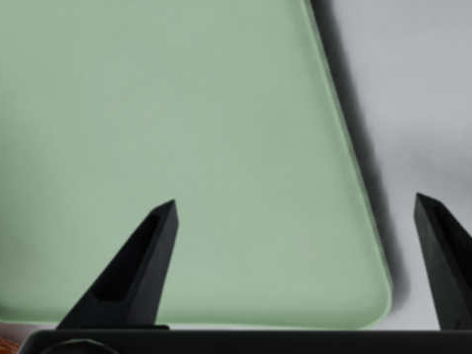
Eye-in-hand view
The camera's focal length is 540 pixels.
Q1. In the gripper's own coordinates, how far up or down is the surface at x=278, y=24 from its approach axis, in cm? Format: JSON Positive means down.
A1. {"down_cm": -3.7}

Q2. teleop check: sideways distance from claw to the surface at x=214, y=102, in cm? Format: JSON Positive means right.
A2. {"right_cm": -4.2}

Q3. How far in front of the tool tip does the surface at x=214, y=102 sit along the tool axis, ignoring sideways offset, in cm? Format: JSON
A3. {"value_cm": 11.3}

